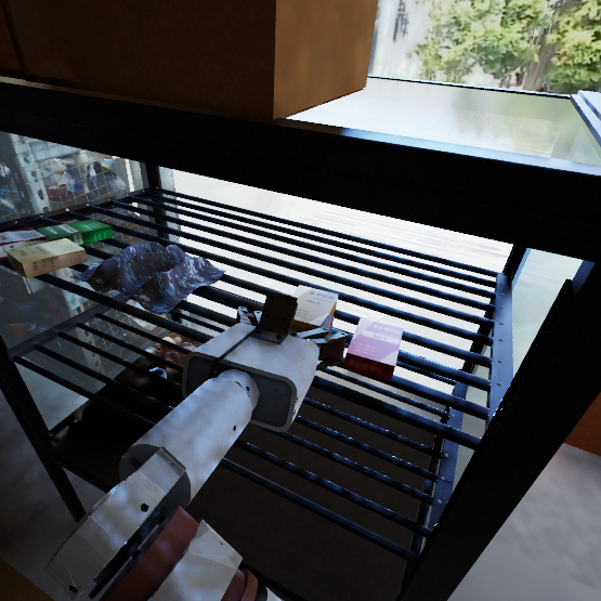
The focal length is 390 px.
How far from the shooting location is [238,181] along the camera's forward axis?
0.949 feet

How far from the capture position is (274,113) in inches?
10.34

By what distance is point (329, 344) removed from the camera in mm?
386

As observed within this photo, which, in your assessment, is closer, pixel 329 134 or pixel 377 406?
pixel 329 134

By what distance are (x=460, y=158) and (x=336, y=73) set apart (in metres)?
0.20

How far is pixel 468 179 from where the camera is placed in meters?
0.23

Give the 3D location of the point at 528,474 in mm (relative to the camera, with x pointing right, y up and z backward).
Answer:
(184, -140, -314)

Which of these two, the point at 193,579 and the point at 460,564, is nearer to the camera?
the point at 193,579

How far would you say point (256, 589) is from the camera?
15.6 cm

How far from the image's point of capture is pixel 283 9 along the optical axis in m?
0.24

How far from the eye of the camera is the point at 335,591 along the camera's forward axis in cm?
68.7

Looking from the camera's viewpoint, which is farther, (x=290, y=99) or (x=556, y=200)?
(x=290, y=99)

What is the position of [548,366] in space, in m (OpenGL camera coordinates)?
(0.165, -0.044, -0.261)

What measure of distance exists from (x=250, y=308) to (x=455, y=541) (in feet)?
1.17

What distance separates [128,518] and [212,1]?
0.29 metres

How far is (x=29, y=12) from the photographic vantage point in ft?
1.00

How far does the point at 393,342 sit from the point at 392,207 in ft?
0.77
